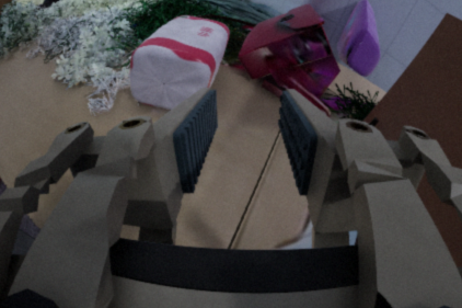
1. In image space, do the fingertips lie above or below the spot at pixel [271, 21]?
Below
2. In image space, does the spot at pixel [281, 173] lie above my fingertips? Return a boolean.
False
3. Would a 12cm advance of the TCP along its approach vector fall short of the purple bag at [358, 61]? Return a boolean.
True
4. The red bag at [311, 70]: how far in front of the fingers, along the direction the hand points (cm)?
24.4cm
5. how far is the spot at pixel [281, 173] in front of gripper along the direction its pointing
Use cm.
9.9cm
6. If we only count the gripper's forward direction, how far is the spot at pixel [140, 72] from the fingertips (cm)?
12.6cm
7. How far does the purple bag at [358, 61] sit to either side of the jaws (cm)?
Right by 17.9cm
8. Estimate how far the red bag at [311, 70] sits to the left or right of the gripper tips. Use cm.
Right by 9.7cm
